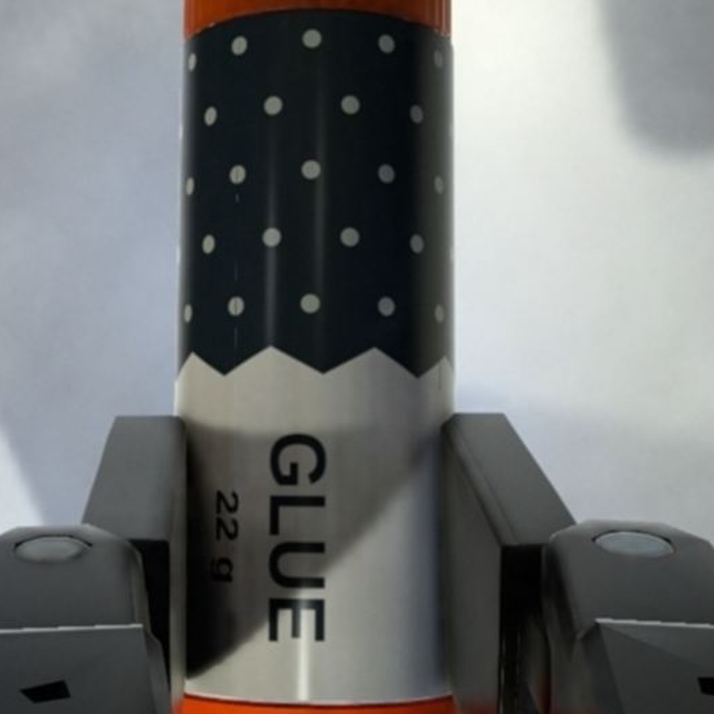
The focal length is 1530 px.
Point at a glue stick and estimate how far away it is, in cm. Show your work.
Location: (310, 369)
Edge pixels: (176, 318), (455, 318)
Size in the image = 455 - 176 = 279 px
Actual size ≈ 2.6 cm
Depth = focal length * actual size / size in the image = 1530 * 2.6 / 279 = 14.3 cm
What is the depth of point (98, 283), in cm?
31.1
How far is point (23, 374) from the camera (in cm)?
32.6
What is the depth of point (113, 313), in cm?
31.3
